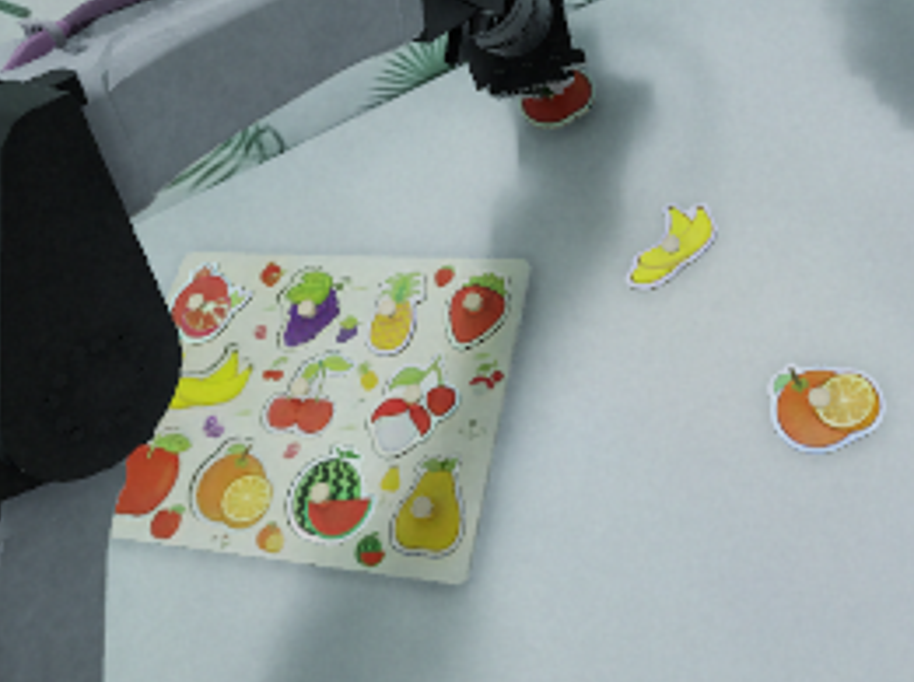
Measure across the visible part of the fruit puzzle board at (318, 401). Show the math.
Real size: about 22.1 cm
Edge pixels: (297, 562), (339, 255)
Apparent size = sqrt((339 - 297)^2 + (562 - 255)^2) = 310 px
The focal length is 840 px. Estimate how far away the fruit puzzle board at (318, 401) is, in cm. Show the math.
Depth = focal length * real size / apparent size = 840 * 22.1 / 310 = 59.9 cm
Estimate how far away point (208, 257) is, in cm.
67.5
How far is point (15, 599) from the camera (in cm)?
28.5
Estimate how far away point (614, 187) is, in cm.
63.0
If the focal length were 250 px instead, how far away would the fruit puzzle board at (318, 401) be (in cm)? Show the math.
Depth = focal length * real size / apparent size = 250 * 22.1 / 310 = 17.8 cm
